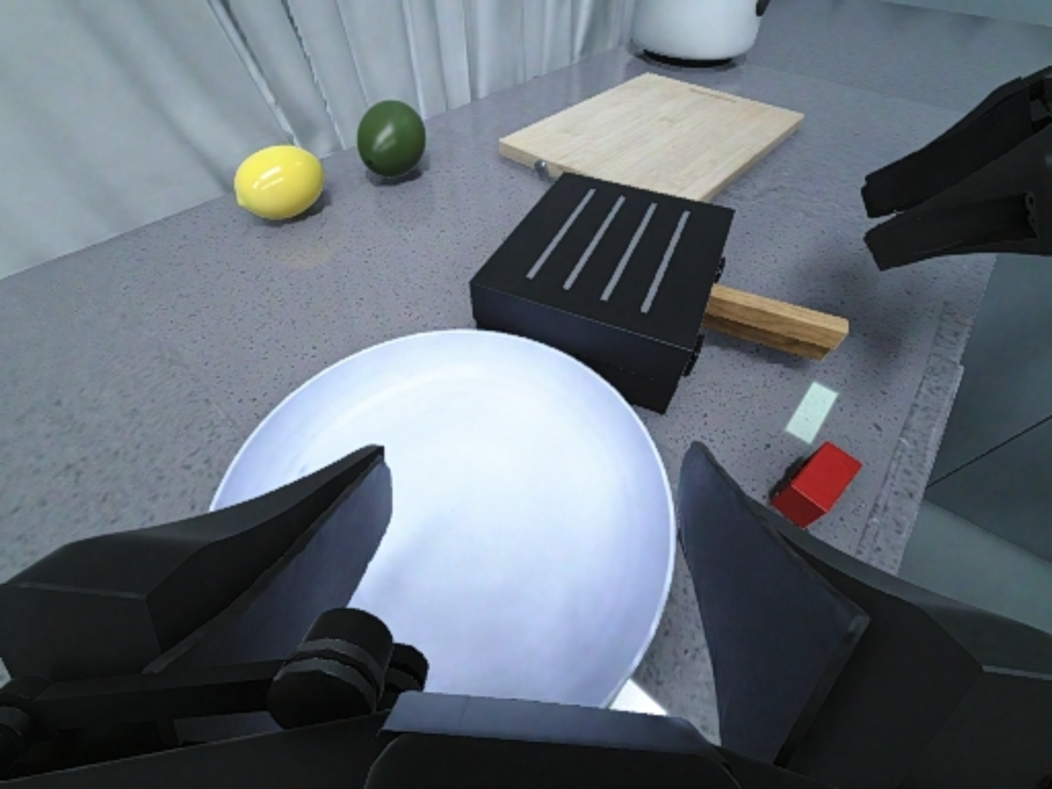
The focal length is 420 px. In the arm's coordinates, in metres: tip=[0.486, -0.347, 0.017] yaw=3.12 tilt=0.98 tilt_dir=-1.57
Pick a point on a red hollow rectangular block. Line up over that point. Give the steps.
Red hollow rectangular block: pixel (835, 475)
Spot straight below the gripper: (529, 582)
Gap right in the image ~ 0.156 m
Gap up in the image ~ 0.058 m
Image right, in the arm's axes = (cos(yaw), sin(yaw)) = (cos(3.12), sin(3.12)) = (-1.000, 0.022)
Image up, in the arm's axes = (-sin(yaw), cos(yaw)) = (-0.022, -1.000)
Move = gap right * image right + gap up * image up = 0.156 * (-1.000, 0.022) + 0.058 * (-0.022, -1.000) = (-0.157, -0.055) m
New position = tip + move = (0.486, -0.347) + (-0.157, -0.055) = (0.329, -0.402) m
Length of the move = sqrt((-0.157)**2 + (-0.055)**2) = 0.166 m
Already lined up (within 0.02 m)? 0.166 >= 0.02, so no
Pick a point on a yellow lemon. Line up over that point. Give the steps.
Yellow lemon: pixel (276, 198)
Spot straight below the gripper: (529, 582)
Gap right in the image ~ -0.245 m
Gap up in the image ~ 0.299 m
Image right, in the arm's axes = (cos(yaw), sin(yaw)) = (cos(3.12), sin(3.12)) = (-1.000, 0.022)
Image up, in the arm's axes = (-sin(yaw), cos(yaw)) = (-0.022, -1.000)
Move = gap right * image right + gap up * image up = -0.245 * (-1.000, 0.022) + 0.299 * (-0.022, -1.000) = (0.238, -0.304) m
New position = tip + move = (0.486, -0.347) + (0.238, -0.304) = (0.724, -0.651) m
Length of the move = sqrt(0.238**2 + (-0.304)**2) = 0.386 m
Already lined up (within 0.02 m)? 0.386 >= 0.02, so no
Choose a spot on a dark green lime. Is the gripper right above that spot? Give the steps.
Dark green lime: pixel (395, 146)
Spot straight below the gripper: (529, 582)
Gap right in the image ~ -0.157 m
Gap up in the image ~ 0.385 m
Image right, in the arm's axes = (cos(yaw), sin(yaw)) = (cos(3.12), sin(3.12)) = (-1.000, 0.022)
Image up, in the arm's axes = (-sin(yaw), cos(yaw)) = (-0.022, -1.000)
Move = gap right * image right + gap up * image up = -0.157 * (-1.000, 0.022) + 0.385 * (-0.022, -1.000) = (0.149, -0.388) m
New position = tip + move = (0.486, -0.347) + (0.149, -0.388) = (0.635, -0.735) m
Length of the move = sqrt(0.149**2 + (-0.388)**2) = 0.416 m
Lined up (within 0.02 m)? 0.416 >= 0.02, so no
